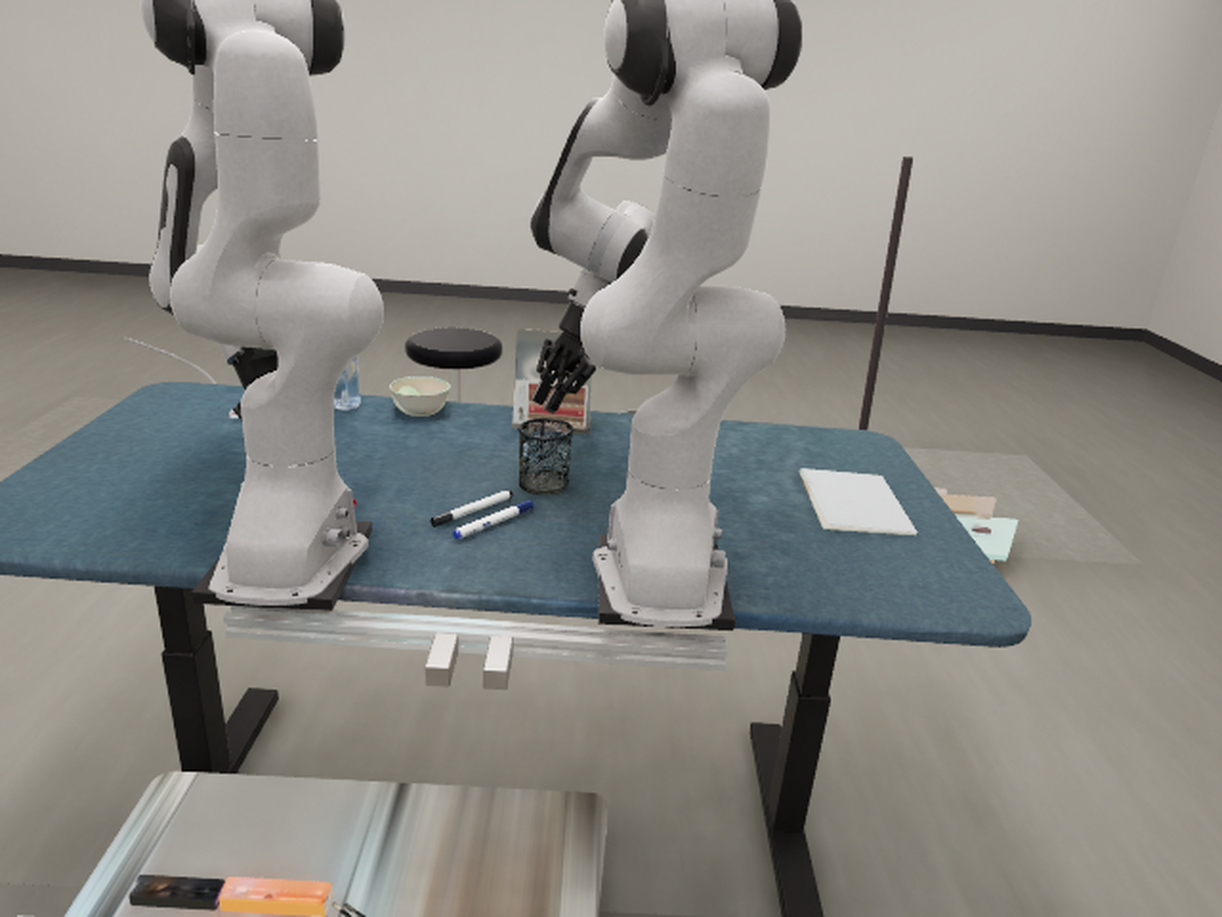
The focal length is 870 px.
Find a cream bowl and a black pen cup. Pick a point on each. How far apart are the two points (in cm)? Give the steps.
Cream bowl: pixel (422, 405), depth ≈ 164.7 cm
Black pen cup: pixel (547, 482), depth ≈ 139.9 cm
Difference in the image plane ≈ 28.8 cm
Depth difference = 164.7 - 139.9 = 24.8 cm
Distance = sqrt(difference in the image plane^2 + depth difference^2) = sqrt(28.8^2 + 24.8^2) = 38.0 cm
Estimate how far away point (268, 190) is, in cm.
96.6
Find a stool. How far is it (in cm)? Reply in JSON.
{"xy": [442, 352], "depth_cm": 283.0}
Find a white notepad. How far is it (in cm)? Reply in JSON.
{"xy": [867, 497], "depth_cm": 146.4}
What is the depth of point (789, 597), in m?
1.177
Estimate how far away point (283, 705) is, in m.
1.993
